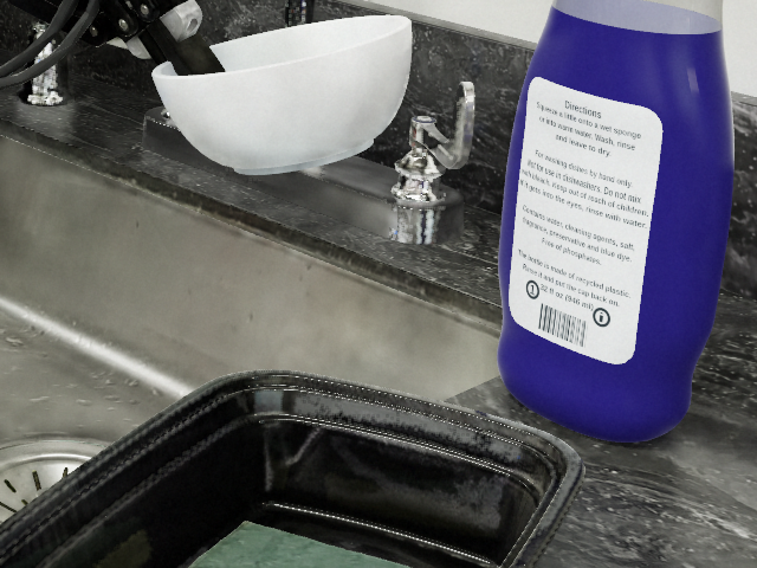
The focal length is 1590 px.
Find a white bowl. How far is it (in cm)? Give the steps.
Pixel: (342, 105)
Opposite edges: (173, 122), (409, 75)
Apparent size = √((409 - 173)² + (122 - 75)²) = 241 px
Physical size ≈ 10.6 cm
Distance = focal length · physical size / apparent size = 1590 · 10.6 / 241 = 69.9 cm
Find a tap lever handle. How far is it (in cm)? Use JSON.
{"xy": [463, 128], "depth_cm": 80.7}
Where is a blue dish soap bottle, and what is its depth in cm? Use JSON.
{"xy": [605, 85], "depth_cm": 63.3}
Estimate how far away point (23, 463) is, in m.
0.954
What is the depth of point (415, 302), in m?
0.864
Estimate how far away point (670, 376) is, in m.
0.666
